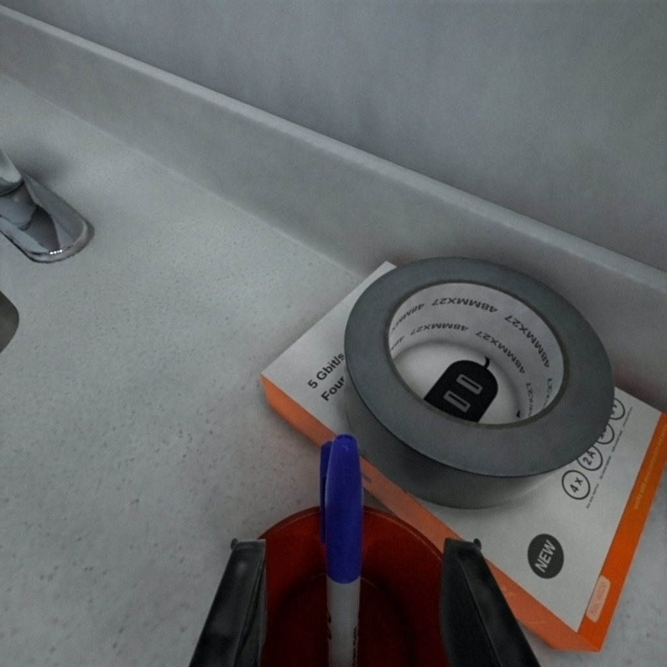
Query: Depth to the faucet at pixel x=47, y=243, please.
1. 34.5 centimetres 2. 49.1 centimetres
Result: 1
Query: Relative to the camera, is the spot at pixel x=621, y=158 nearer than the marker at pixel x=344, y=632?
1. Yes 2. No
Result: 2
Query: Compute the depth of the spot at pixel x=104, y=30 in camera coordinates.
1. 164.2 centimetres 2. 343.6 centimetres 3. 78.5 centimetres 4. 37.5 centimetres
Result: 4
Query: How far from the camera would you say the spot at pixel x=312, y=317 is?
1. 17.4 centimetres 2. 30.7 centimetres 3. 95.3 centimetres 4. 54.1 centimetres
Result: 2
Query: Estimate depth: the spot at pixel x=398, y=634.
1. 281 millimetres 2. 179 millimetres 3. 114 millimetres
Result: 2
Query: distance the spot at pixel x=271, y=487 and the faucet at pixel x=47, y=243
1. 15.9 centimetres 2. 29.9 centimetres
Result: 2
